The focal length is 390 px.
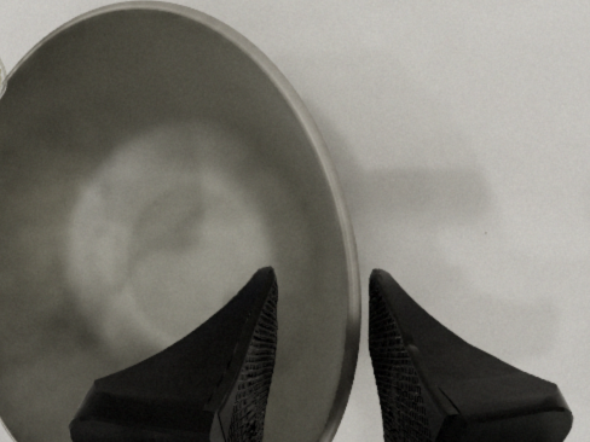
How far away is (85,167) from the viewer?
0.21 metres

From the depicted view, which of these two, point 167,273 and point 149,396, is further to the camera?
point 167,273

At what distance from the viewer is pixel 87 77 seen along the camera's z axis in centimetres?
16.6

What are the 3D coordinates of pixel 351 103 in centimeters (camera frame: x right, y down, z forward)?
(2.8, -5.9, 18.7)

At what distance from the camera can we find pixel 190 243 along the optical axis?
0.21 metres

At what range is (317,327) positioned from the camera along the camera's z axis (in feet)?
0.55

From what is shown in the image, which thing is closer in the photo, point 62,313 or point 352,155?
point 352,155

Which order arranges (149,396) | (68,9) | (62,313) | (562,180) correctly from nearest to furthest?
(149,396) → (562,180) → (62,313) → (68,9)

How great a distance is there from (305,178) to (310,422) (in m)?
0.10

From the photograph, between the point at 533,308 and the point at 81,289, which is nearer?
the point at 533,308

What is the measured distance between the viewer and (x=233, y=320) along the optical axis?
0.08 m

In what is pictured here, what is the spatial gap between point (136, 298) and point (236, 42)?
175 millimetres

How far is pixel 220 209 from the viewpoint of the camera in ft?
0.68

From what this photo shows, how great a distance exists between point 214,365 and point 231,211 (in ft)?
0.48

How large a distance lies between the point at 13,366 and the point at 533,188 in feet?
0.95

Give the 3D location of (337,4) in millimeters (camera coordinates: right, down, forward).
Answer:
(24, -119, 190)

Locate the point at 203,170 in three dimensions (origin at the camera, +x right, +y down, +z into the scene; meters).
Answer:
(-0.050, -0.027, 0.208)

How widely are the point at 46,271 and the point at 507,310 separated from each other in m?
0.26

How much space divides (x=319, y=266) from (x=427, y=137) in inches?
3.14

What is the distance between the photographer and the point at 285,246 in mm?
190

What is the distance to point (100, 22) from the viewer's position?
0.13m

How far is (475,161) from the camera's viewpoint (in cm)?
16.9

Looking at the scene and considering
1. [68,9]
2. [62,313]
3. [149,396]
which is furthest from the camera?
[68,9]
